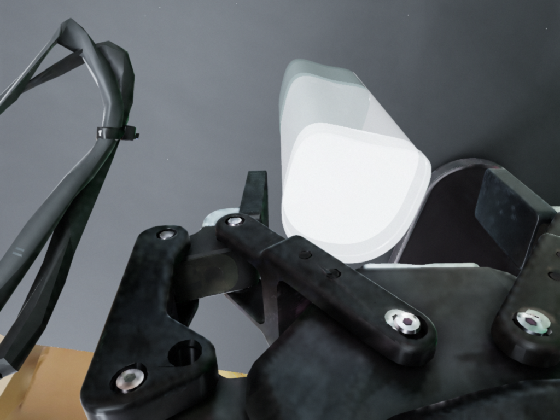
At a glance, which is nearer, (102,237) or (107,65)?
(107,65)

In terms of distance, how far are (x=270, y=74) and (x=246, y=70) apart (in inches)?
0.93

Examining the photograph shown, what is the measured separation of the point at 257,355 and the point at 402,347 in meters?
0.562

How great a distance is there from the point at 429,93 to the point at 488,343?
37.0 cm

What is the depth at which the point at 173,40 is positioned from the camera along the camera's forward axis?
0.373 meters

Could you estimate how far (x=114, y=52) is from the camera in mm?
97

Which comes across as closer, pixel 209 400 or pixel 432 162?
pixel 209 400

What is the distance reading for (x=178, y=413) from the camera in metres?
0.073

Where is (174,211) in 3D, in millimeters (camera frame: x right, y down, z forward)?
(-124, 2, 468)

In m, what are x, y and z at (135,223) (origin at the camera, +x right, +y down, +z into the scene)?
(-0.174, 0.016, 0.475)

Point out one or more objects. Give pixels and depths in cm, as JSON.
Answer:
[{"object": "translucent tank", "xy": [309, 94], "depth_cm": 26.7}]

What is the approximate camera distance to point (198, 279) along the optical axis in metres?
0.114

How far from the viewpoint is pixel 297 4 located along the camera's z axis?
0.358 metres

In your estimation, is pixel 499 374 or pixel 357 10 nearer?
pixel 499 374

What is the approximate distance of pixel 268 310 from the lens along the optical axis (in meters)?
0.103

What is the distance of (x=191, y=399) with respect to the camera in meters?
0.072

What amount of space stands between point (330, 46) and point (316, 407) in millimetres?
365

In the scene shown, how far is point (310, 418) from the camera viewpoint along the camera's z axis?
2.55 inches
